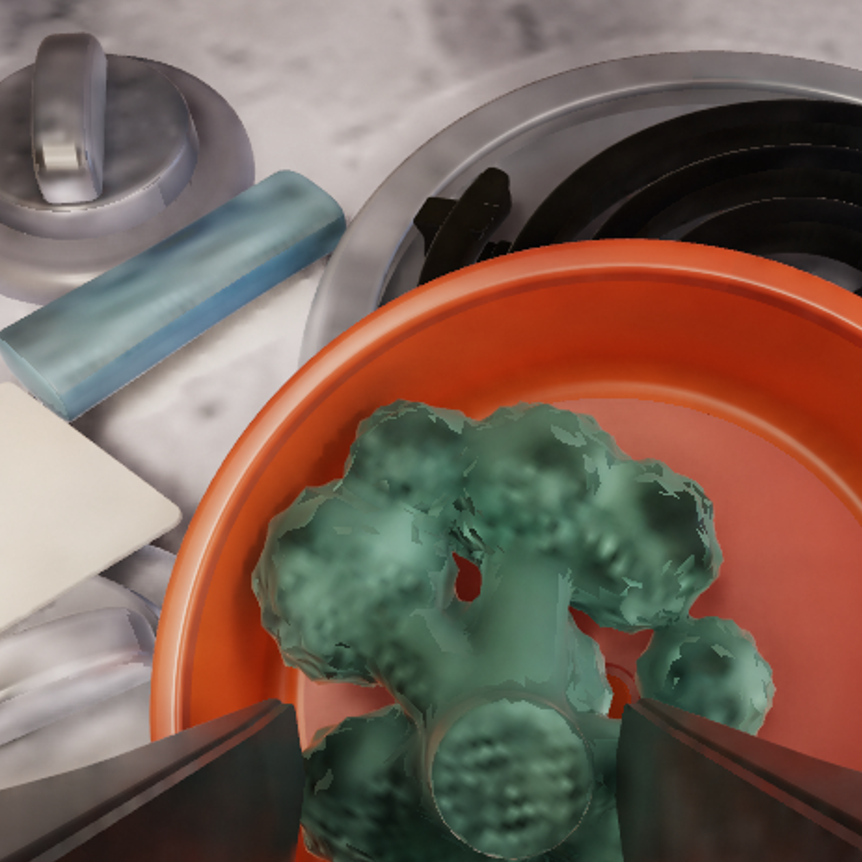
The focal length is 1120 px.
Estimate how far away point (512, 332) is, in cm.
12.0
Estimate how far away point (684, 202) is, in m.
0.166
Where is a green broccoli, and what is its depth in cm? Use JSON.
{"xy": [486, 704], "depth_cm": 9.8}
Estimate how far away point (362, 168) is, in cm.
19.2
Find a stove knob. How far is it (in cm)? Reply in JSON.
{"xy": [45, 148], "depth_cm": 16.8}
